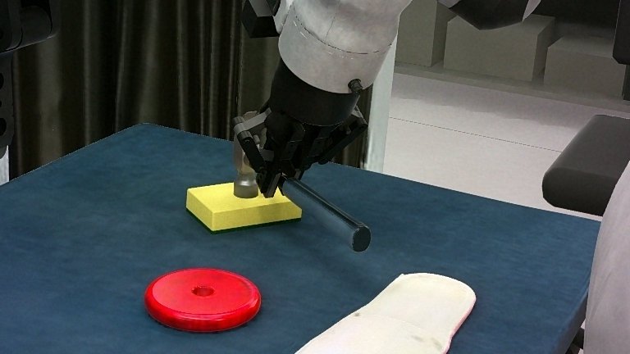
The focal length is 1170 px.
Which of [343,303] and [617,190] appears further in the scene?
[343,303]

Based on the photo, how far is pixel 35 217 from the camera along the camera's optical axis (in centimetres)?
113.3

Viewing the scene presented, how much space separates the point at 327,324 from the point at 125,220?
27.7cm

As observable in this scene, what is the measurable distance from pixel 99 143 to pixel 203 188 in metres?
0.229

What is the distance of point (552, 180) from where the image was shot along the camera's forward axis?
1908 mm

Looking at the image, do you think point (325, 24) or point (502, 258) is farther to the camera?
point (502, 258)

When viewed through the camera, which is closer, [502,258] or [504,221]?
[502,258]

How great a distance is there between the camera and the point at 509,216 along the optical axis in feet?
3.955

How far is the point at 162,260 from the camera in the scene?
1057 mm

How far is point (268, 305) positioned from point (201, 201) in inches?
7.22

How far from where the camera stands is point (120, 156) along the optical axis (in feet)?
4.295

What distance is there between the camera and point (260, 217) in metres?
1.138

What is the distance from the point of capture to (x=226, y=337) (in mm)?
930

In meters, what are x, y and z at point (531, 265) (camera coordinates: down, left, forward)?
(0.083, -0.203, 1.093)

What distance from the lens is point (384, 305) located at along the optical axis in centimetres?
98.2

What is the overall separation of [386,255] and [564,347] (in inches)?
7.64

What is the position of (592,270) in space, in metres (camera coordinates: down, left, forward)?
(0.019, -0.055, 0.230)
